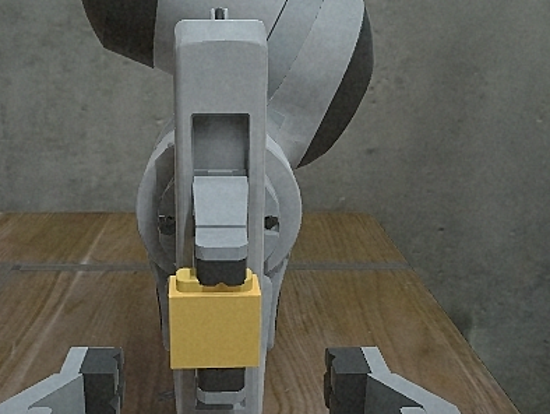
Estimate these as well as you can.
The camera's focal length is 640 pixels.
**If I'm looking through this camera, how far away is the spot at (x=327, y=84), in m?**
I'd say 0.373 m.

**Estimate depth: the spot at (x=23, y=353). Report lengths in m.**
Maybe 0.553 m.

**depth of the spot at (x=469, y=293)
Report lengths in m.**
Looks like 1.038 m.

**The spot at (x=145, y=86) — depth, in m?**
0.923 m from the camera.

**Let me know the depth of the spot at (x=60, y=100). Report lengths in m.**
Depth: 0.921 m.

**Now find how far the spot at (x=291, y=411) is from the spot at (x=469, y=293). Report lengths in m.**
~0.622 m

